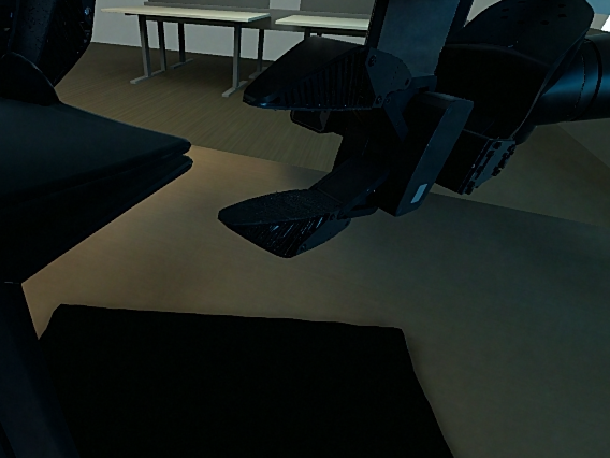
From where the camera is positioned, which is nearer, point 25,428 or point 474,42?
point 25,428

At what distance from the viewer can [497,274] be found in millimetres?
418

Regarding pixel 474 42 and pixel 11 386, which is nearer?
pixel 11 386

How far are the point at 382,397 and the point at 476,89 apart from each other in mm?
261

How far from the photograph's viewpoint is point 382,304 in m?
0.35

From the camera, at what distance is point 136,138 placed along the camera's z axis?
8.6cm

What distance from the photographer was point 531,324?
370mm

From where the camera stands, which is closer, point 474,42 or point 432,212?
point 474,42

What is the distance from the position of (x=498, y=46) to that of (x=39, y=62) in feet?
1.03

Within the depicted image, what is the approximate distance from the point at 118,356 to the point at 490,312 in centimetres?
34.0

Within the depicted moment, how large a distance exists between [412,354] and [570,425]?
0.10 metres

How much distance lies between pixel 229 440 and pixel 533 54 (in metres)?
0.35

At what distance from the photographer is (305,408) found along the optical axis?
0.828ft

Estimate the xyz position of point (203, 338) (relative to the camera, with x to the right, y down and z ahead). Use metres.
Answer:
(-0.093, 0.089, 0.271)

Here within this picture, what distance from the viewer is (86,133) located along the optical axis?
7.6cm

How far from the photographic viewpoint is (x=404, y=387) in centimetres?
28.4

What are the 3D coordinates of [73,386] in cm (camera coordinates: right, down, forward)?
(-17.4, 11.4, 21.6)

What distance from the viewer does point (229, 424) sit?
9.05 inches

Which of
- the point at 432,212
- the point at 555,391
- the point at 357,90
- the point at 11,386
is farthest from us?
the point at 432,212

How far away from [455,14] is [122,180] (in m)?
0.66

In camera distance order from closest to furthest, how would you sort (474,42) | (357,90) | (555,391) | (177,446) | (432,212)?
(357,90) < (177,446) < (474,42) < (555,391) < (432,212)

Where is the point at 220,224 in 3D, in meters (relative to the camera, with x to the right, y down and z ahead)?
(-0.116, -0.009, 0.395)

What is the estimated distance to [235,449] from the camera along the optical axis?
0.22 m
